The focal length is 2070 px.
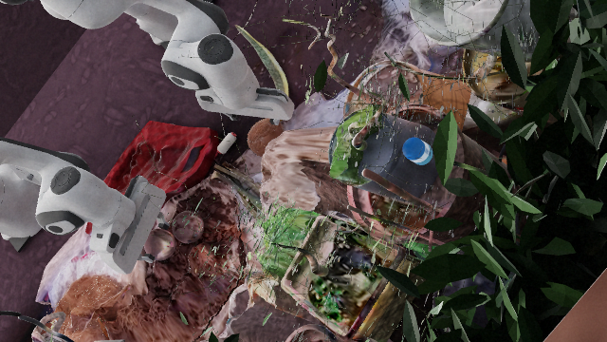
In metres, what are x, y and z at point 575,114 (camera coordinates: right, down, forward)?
(0.397, -0.082, 3.021)

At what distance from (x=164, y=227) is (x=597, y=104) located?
1668 mm

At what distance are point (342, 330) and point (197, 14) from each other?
74.7 centimetres

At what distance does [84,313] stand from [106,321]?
0.053 meters

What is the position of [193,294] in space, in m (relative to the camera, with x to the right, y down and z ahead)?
(-0.238, 0.265, 4.460)

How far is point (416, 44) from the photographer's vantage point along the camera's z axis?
14.027 ft

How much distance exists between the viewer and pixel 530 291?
3129 mm

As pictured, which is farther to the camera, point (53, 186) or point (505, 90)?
point (53, 186)

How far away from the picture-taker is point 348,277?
12.886ft

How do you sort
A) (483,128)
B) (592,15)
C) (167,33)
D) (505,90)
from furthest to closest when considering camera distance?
(167,33), (505,90), (483,128), (592,15)

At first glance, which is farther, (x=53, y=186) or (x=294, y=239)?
(x=53, y=186)

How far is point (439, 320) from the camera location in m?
3.222

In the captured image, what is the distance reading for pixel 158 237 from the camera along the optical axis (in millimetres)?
4461

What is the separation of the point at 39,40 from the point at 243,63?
99.5cm

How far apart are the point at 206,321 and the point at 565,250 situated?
1.496 meters

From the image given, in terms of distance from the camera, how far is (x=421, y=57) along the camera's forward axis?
168.50 inches

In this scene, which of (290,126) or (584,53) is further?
(290,126)

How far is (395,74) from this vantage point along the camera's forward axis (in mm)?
4060

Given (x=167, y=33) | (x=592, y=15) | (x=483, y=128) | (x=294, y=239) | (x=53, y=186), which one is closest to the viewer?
(x=592, y=15)

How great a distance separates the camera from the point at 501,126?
12.948 feet

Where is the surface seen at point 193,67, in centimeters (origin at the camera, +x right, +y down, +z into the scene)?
(-22.1, -20.7, 416.2)

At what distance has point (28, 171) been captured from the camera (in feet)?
16.078

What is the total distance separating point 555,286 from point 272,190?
120.8 cm
